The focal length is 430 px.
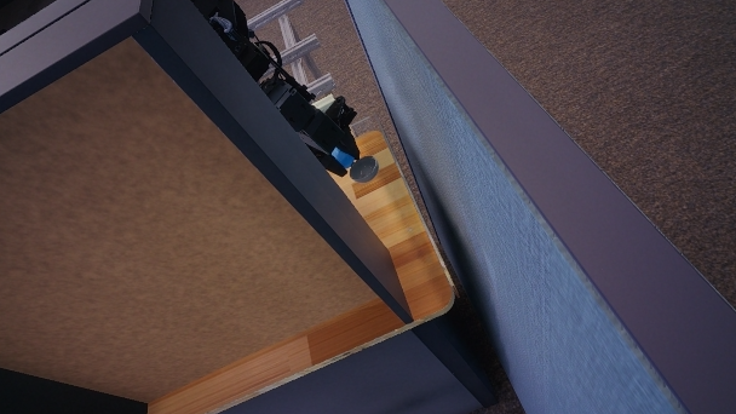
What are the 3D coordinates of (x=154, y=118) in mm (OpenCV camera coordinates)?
(-120, -50, 242)

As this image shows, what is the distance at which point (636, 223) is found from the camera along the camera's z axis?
0.159 metres

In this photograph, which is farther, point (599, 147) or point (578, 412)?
point (599, 147)

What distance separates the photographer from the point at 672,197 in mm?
916

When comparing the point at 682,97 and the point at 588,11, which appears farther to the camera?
the point at 588,11

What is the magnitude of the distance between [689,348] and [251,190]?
9.99 inches

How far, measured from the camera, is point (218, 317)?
41.0 centimetres

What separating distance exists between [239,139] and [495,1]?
5.118ft

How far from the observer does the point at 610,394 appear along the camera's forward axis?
18.7 centimetres

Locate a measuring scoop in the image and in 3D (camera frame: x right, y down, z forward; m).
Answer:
[357, 173], at (-0.012, -0.038, 0.494)

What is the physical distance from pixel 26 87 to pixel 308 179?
0.154 metres

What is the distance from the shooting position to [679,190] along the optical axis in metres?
0.919

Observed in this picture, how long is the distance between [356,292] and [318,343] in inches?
2.86

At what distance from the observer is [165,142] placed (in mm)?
255

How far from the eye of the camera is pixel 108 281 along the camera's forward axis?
13.10 inches

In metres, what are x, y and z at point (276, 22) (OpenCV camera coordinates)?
(-0.444, -0.895, 2.081)

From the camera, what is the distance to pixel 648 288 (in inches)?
5.70

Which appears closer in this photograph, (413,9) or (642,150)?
(413,9)
